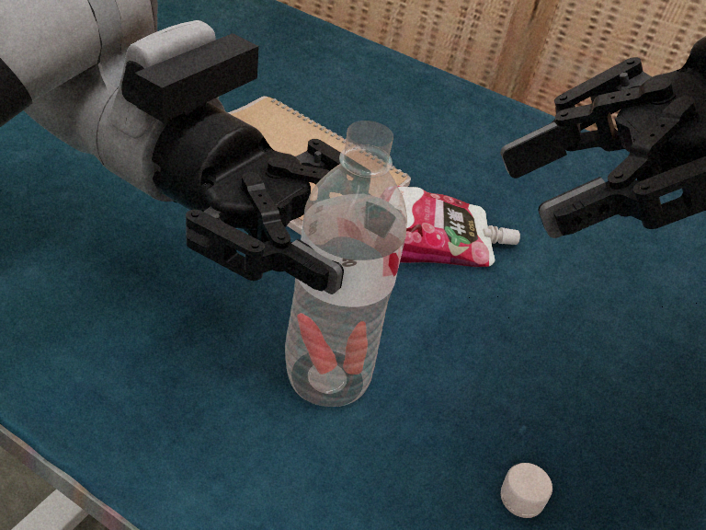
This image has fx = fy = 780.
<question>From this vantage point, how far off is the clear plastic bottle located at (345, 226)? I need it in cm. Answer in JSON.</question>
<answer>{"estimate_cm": 47.0}</answer>
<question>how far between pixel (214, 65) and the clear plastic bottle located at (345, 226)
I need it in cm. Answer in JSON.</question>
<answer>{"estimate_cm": 14.6}</answer>
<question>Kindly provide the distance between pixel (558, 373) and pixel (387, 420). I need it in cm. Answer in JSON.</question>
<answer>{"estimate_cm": 15.9}</answer>
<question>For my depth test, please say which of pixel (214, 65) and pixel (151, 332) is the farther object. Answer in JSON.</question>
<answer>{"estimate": "pixel (151, 332)"}</answer>
